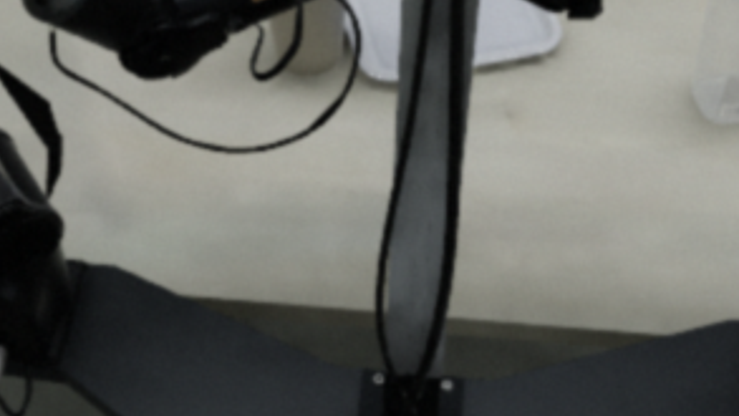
Input: Work out how far the clear container at (x=735, y=26) is from the camera's viewpoint. Answer in feet.
Output: 4.0 ft
Input: Say whether the surface at (x=609, y=26) is located less than 8 ft from the camera that shot this. (Y/N)
Output: Y
Input: Kindly provide the distance between the surface at (x=26, y=369) and the clear container at (x=735, y=26). Answer in feet.
Output: 2.0 ft
Input: Estimate depth: the surface at (x=336, y=76). Answer in feet.
Output: 4.4 ft
Input: what depth is the surface at (x=97, y=233) at
Answer in feet.
Output: 4.1 ft
